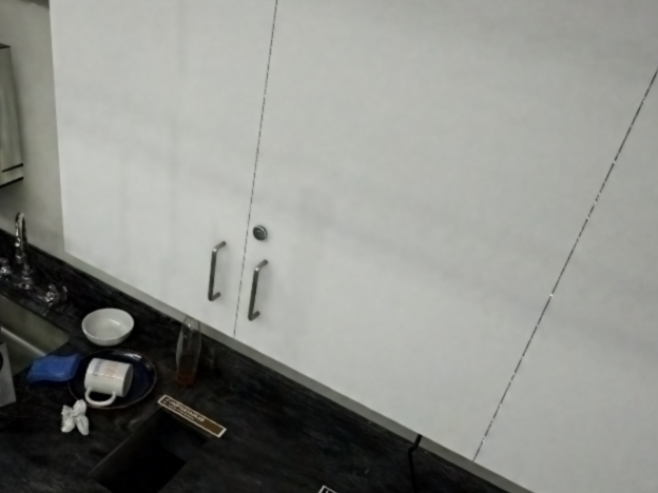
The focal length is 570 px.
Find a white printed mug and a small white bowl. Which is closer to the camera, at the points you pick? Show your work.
White printed mug: at (107, 374), depth ≈ 140.0 cm
Small white bowl: at (98, 329), depth ≈ 164.0 cm
Comparison: 140.0 < 164.0
Closer to the camera: white printed mug
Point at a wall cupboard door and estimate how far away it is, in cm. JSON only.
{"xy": [146, 114], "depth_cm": 90.6}
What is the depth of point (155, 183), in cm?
95.4
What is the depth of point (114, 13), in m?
0.86
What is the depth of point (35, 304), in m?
1.71
